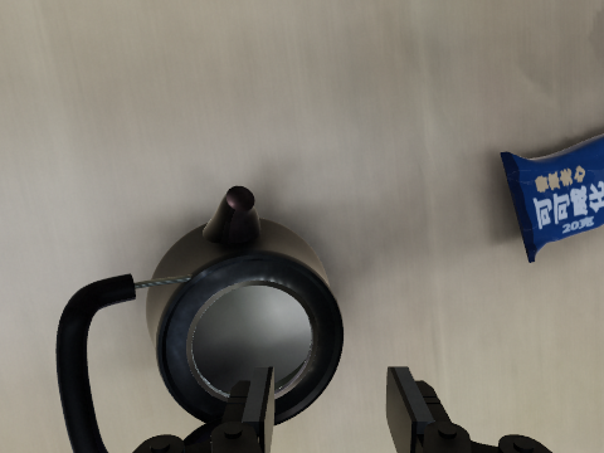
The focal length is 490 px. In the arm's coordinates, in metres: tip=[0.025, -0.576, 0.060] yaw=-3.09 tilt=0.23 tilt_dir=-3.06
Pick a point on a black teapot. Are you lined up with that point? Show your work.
Black teapot: pixel (212, 317)
Going straight down, the gripper lands at: (283, 313)
Error right in the picture ≈ -0.037 m
Error up in the picture ≈ 0.001 m
Picture right, in the arm's axes = (cos(yaw), sin(yaw)) = (cos(-3.09), sin(-3.09)) = (-0.999, -0.052)
Picture up, in the arm's axes = (-sin(yaw), cos(yaw)) = (0.052, -0.999)
Move = error right × picture right + error up × picture up = -0.037 × (-0.999, -0.052) + 0.001 × (0.052, -0.999) = (0.037, 0.001) m
Target = tip + move = (0.025, -0.576) + (0.037, 0.001) = (0.062, -0.575) m
Length of the move = √(0.037² + 0.001²) = 0.037 m
Lined up (within 0.02 m)? 0.037 ≥ 0.02, so no
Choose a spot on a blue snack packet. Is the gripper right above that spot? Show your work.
Blue snack packet: pixel (589, 194)
Going straight down, the gripper lands at: (283, 313)
Error right in the picture ≈ 0.176 m
Error up in the picture ≈ 0.058 m
Picture right, in the arm's axes = (cos(yaw), sin(yaw)) = (cos(-3.09), sin(-3.09)) = (-0.999, -0.052)
Picture up, in the arm's axes = (-sin(yaw), cos(yaw)) = (0.052, -0.999)
Move = error right × picture right + error up × picture up = 0.176 × (-0.999, -0.052) + 0.058 × (0.052, -0.999) = (-0.173, -0.067) m
Target = tip + move = (0.025, -0.576) + (-0.173, -0.067) = (-0.148, -0.643) m
Length of the move = √((-0.173)² + (-0.067)²) = 0.186 m
Lined up (within 0.02 m)? 0.186 ≥ 0.02, so no
